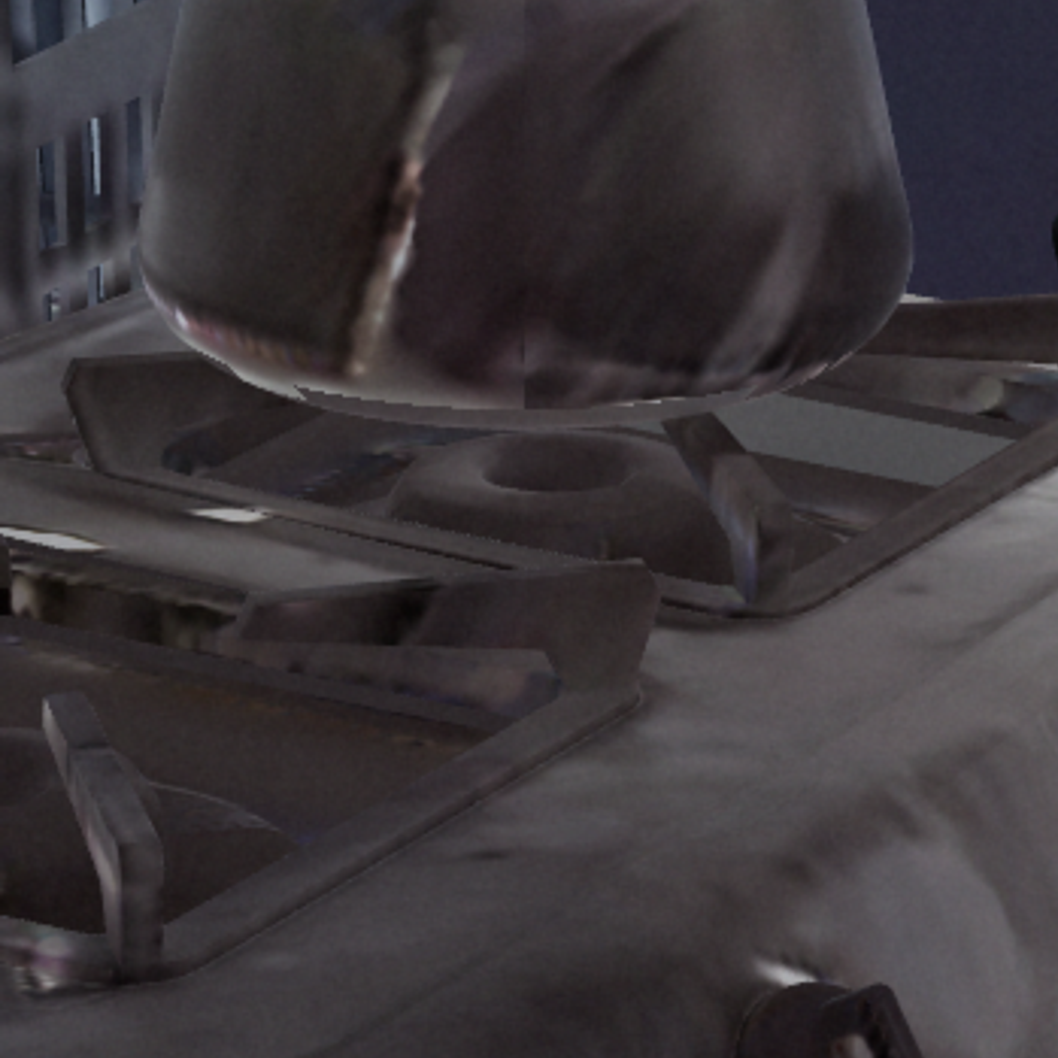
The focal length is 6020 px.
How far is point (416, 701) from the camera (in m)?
1.28
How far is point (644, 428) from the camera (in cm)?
158.6
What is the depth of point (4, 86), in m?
1.49
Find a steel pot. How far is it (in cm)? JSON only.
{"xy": [650, 25], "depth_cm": 130.6}
